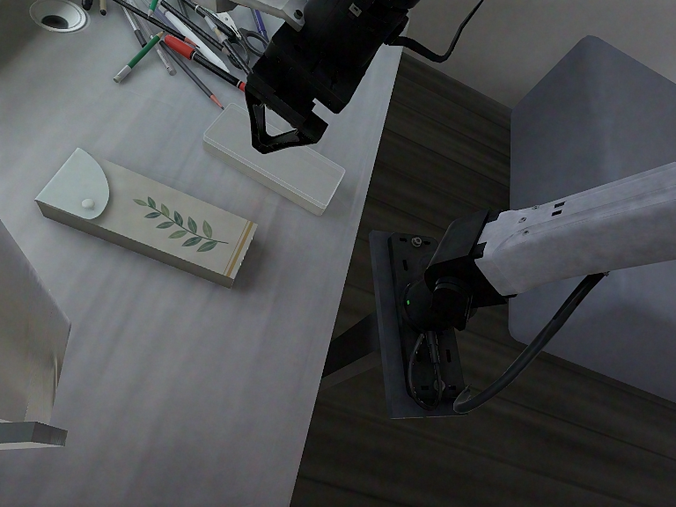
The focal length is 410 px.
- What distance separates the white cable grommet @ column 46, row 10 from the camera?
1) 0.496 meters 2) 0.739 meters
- 1
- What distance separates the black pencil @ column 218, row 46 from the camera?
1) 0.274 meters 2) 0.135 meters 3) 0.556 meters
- 3
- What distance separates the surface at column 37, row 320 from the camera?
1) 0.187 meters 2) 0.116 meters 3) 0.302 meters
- 1
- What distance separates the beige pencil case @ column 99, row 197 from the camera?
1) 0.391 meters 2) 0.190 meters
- 1
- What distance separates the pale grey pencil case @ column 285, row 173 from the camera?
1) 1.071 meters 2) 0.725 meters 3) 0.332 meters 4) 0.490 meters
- 4
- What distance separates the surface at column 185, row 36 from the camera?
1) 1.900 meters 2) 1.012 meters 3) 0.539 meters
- 3
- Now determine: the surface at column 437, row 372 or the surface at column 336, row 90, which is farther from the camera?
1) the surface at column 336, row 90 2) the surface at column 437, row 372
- 2
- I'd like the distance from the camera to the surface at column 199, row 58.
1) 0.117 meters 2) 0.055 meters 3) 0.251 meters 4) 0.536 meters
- 4
